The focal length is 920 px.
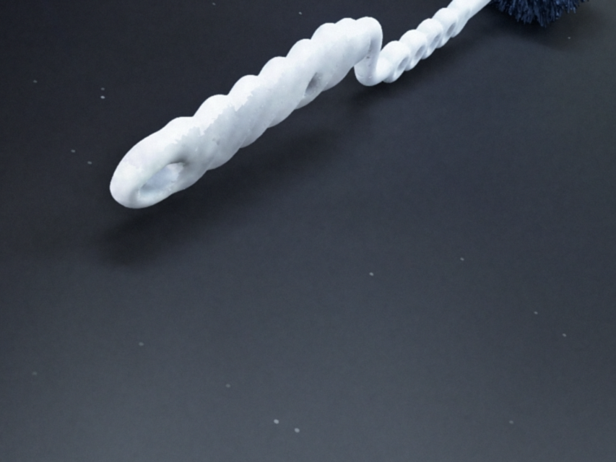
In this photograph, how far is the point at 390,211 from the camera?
0.281 metres

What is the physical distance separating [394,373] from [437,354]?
16mm

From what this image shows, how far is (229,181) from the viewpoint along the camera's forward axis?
0.267 m

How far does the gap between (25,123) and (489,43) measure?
0.719 ft

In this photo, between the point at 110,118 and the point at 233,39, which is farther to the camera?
the point at 233,39

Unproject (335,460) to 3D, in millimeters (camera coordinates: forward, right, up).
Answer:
(203, 6, -51)

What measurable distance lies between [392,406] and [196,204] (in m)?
0.079

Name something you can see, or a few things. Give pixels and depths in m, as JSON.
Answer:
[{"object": "bottle brush", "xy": [144, 178], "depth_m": 0.220}]

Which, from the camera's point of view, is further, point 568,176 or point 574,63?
point 574,63

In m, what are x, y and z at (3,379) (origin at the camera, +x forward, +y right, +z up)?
(0.192, -0.063, -0.031)

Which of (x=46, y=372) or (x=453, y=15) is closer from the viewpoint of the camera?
(x=46, y=372)

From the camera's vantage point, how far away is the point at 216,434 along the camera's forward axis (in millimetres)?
198

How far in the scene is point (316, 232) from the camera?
26.2cm

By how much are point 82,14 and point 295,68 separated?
9.3cm

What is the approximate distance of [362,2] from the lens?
15.35 inches

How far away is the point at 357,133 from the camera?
1.015ft

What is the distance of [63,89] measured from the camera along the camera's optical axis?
27.5cm

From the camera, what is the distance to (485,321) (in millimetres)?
256
